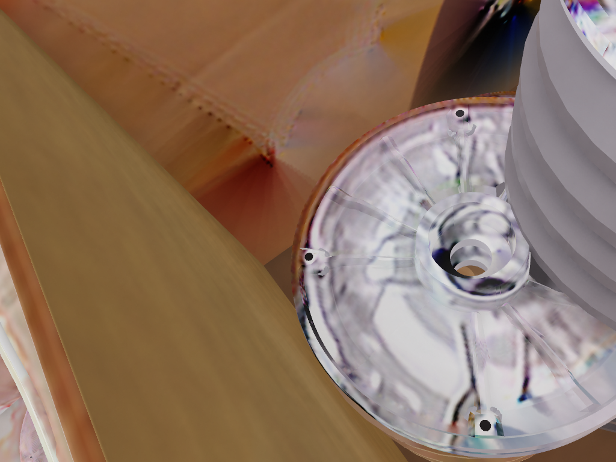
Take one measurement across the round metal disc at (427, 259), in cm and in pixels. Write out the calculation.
Real span ~ 13.7 cm
Endpoints: (371, 129), (511, 452)
Span in pixels = sqrt((511 - 371)**2 + (452 - 129)**2) = 352 px
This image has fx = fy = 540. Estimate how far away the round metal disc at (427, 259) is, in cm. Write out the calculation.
Depth = focal length * real span / span in pixels = 540 * 13.7 / 352 = 21.0 cm
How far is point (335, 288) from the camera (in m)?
0.21
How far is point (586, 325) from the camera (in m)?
0.18
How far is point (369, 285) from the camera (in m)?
0.21
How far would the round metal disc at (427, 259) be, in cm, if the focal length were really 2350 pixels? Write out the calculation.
Depth = focal length * real span / span in pixels = 2350 * 13.7 / 352 = 91.5 cm
